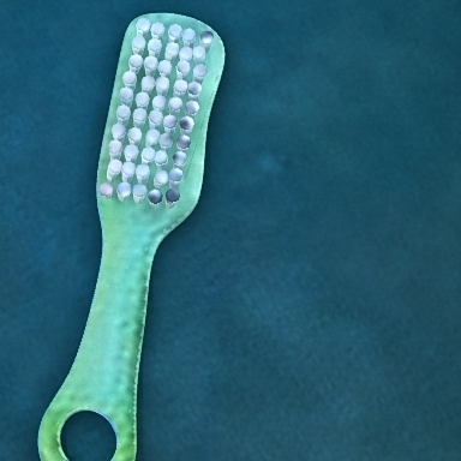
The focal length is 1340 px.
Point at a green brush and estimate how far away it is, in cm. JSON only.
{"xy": [141, 117], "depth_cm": 44.6}
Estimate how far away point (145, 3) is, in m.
0.47
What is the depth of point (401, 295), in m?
0.45
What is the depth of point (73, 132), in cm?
46.1
